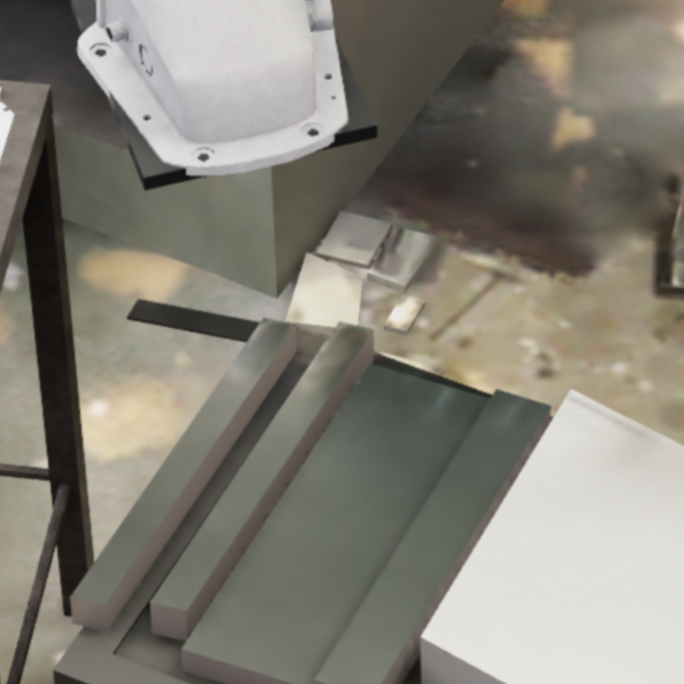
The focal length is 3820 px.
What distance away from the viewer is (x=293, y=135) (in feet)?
8.796

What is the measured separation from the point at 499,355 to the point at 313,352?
0.591 m

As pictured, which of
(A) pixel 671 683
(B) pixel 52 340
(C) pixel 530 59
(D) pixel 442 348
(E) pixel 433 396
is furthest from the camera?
(C) pixel 530 59

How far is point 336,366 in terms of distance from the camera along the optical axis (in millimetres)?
2764

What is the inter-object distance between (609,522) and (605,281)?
0.844m

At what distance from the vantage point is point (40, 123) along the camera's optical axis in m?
2.762

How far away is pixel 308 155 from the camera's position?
339.2 centimetres

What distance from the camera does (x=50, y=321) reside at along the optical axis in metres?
2.933

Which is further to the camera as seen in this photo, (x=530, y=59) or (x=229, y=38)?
(x=530, y=59)

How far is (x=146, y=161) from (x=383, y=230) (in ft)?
2.762

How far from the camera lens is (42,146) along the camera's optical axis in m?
2.775

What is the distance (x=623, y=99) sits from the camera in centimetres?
361.9

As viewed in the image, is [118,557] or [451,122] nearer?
[118,557]

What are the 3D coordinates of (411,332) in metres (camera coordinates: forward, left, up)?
(3.414, -0.062, 0.008)

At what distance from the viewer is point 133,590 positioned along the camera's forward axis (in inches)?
105.07

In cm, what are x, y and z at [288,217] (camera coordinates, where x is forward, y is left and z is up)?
(340.0, 4.8, 11.1)

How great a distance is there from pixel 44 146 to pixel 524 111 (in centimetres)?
90.4
